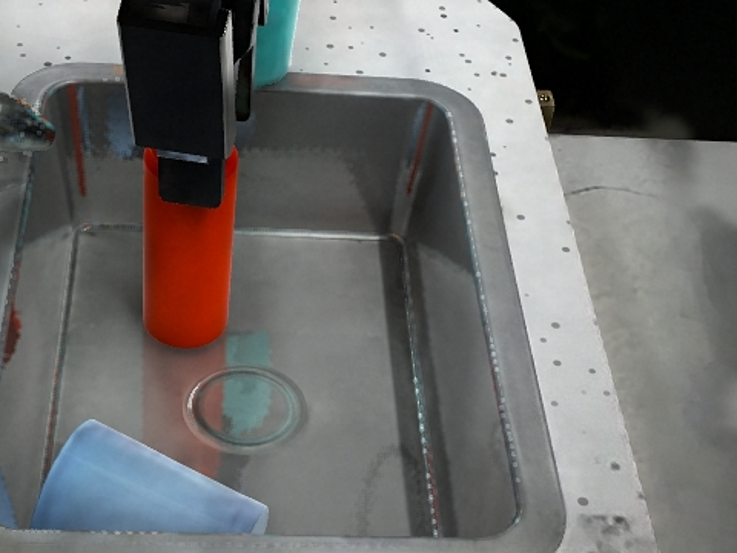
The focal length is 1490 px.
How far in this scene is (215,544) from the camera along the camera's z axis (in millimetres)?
423

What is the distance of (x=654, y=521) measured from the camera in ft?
3.90

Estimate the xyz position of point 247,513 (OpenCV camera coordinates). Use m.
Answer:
(-0.038, 0.075, 0.469)

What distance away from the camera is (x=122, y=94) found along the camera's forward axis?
592 mm

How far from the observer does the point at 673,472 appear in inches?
48.45

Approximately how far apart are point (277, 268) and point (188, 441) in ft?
0.34

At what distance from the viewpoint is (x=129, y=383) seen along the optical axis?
0.56 metres

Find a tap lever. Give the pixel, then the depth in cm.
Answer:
[6, 112], 51.4 cm

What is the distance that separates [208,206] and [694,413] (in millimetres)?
854

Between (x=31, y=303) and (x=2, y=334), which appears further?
(x=31, y=303)

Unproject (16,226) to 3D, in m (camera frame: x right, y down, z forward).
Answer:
(-0.123, -0.017, 0.517)

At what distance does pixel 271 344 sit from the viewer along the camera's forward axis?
583 mm

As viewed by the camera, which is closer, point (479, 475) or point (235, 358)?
point (479, 475)

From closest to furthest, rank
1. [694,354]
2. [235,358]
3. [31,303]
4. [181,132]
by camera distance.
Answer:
[181,132], [31,303], [235,358], [694,354]

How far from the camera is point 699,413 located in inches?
50.59

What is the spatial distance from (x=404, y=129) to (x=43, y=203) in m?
0.15

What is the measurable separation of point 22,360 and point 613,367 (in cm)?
88.4

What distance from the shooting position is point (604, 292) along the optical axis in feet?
4.57
